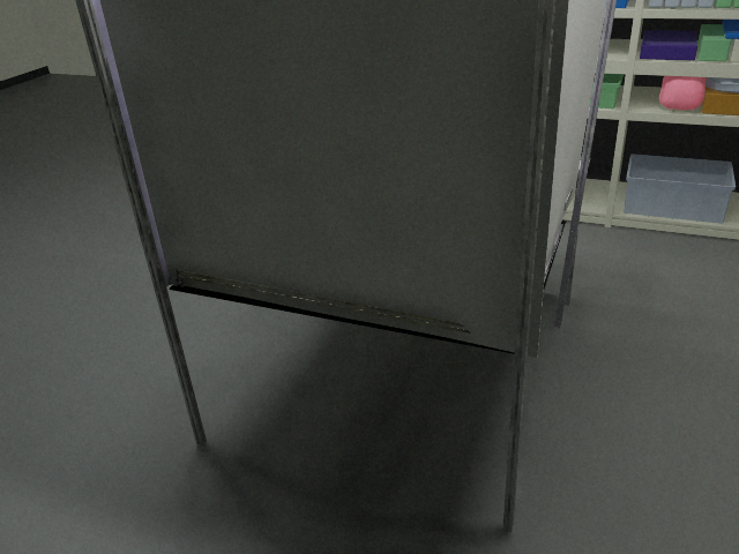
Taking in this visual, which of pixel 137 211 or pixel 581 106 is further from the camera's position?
pixel 581 106

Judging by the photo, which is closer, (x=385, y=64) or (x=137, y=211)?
(x=385, y=64)

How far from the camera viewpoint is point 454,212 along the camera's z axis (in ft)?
5.668

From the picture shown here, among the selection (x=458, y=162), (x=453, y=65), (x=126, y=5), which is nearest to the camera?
(x=453, y=65)

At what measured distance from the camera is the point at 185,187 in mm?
2075

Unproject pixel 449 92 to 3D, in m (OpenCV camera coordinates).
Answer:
(0.189, -0.435, 1.562)

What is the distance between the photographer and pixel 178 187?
6.846 feet

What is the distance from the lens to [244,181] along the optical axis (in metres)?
1.965

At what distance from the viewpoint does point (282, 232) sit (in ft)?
6.582

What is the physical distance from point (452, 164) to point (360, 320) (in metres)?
0.629

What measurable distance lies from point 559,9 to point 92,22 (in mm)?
1237

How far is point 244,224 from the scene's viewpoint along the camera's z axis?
6.737ft

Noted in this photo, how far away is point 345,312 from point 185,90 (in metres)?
0.806

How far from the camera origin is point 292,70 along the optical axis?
1708 millimetres

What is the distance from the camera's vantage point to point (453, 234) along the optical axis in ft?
5.789

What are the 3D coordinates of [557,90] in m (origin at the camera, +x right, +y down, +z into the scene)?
(0.413, -0.411, 1.457)

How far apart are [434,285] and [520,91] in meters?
0.609

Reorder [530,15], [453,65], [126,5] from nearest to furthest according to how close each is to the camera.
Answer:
[530,15] < [453,65] < [126,5]

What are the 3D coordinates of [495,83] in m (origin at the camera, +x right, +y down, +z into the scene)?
(0.288, -0.440, 1.505)

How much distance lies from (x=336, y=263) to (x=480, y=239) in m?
0.466

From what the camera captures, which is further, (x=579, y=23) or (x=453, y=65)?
(x=579, y=23)

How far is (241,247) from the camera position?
2109mm

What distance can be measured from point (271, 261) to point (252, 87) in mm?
553
